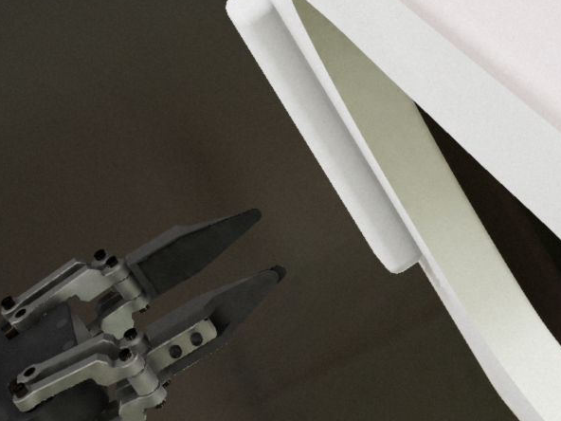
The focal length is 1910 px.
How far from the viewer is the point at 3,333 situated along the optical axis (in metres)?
0.834

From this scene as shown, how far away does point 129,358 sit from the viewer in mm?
762

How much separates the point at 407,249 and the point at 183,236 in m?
0.098

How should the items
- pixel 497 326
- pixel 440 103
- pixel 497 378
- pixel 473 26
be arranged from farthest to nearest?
pixel 497 378
pixel 497 326
pixel 440 103
pixel 473 26

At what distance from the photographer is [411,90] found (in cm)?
52.7

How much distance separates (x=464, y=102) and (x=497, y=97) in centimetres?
4.7

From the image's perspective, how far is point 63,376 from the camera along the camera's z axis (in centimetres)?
76.4

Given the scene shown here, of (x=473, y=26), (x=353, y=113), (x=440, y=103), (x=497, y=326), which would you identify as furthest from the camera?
(x=497, y=326)

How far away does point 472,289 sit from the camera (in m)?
0.782

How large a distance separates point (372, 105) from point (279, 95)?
58 mm

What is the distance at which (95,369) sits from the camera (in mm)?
763

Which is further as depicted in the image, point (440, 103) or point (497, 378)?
point (497, 378)

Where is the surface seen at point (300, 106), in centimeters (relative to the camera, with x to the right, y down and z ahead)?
(0.8, -4.2, 77.0)

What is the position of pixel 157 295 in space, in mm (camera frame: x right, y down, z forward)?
(-54, 37, 839)

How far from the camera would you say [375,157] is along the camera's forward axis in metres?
0.750

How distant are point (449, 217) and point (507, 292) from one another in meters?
0.042

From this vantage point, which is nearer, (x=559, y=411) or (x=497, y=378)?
(x=559, y=411)

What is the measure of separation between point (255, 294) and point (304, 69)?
9.4 centimetres

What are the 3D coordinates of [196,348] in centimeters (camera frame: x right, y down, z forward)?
(-3.4, 5.6, 77.6)

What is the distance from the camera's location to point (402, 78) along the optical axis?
0.530 metres

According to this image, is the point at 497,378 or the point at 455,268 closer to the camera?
the point at 455,268

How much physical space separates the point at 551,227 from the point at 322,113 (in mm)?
334

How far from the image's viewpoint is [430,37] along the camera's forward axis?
0.441 metres
